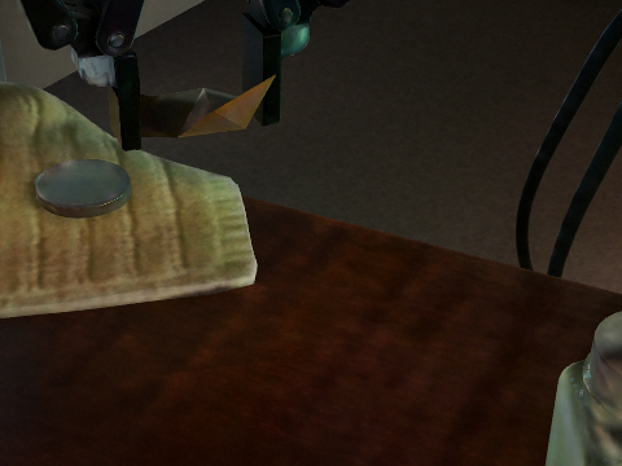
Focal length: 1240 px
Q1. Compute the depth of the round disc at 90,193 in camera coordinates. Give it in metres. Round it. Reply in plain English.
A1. I'd estimate 0.55 meters.

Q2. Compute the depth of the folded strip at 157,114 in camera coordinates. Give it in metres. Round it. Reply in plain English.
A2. I'd estimate 0.46 meters.

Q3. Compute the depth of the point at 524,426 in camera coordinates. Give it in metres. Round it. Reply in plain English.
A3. I'd estimate 0.44 meters.

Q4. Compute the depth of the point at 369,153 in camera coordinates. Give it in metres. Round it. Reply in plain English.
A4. I'd estimate 2.12 meters.

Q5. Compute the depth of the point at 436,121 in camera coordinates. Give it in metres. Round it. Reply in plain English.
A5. I'd estimate 2.22 meters.

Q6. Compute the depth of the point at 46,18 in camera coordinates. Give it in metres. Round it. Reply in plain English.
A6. I'd estimate 0.40 meters.

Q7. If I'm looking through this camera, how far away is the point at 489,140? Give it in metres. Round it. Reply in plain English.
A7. The point at 489,140 sits about 2.16 meters away.

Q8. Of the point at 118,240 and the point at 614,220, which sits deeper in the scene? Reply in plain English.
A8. My answer is the point at 614,220.

